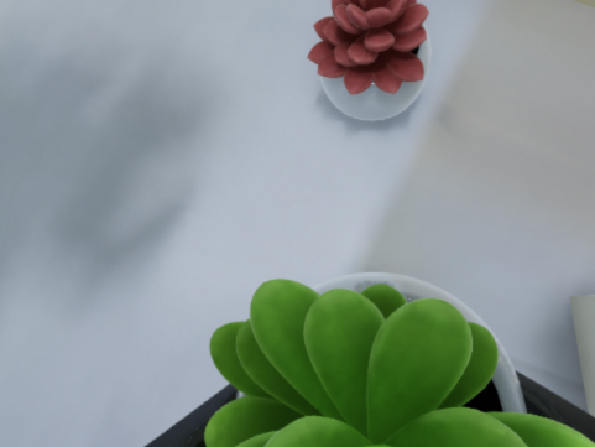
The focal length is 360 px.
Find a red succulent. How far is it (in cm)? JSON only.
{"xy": [366, 82], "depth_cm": 17.9}
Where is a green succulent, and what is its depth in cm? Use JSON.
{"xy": [377, 441], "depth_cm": 5.4}
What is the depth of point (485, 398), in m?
0.069
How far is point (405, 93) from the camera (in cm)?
19.2
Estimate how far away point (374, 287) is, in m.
0.067
